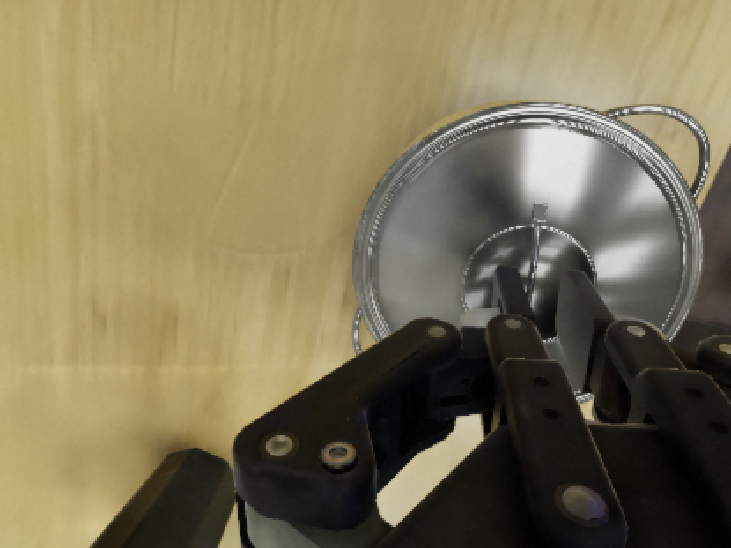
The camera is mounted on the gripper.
Tell me the distance from the camera to the pot near (356, 339). (Unit: inches) Digits only.
8.6

Nearer to camera: the point at (462, 224), or the point at (474, 356)?
point at (474, 356)

For this image, is the camera closer to the point at (347, 6) or not, when compared with the point at (284, 252)?
Yes

Please identify which of the point at (275, 194) and the point at (92, 377) is nearest the camera.
point at (275, 194)

